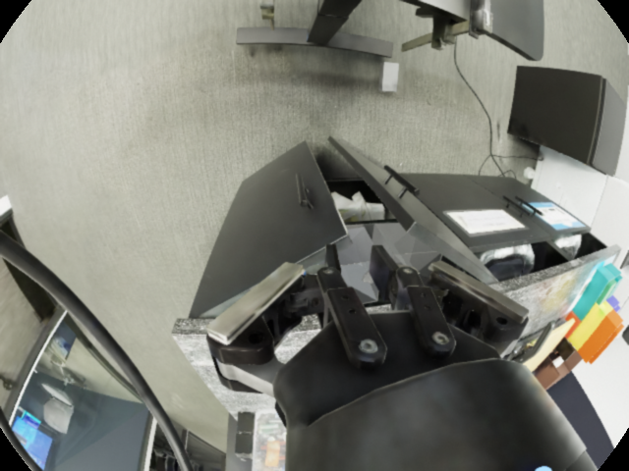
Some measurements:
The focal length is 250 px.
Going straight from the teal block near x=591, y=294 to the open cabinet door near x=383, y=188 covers 86 centimeters.
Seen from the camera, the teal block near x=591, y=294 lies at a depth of 47 centimeters.
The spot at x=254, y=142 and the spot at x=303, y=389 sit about 108 centimeters from each other.
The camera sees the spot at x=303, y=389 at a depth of 6 centimeters.
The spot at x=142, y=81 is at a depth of 79 centimeters.
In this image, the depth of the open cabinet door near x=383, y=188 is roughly 43 centimeters.
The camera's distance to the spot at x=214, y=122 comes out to 95 centimeters.
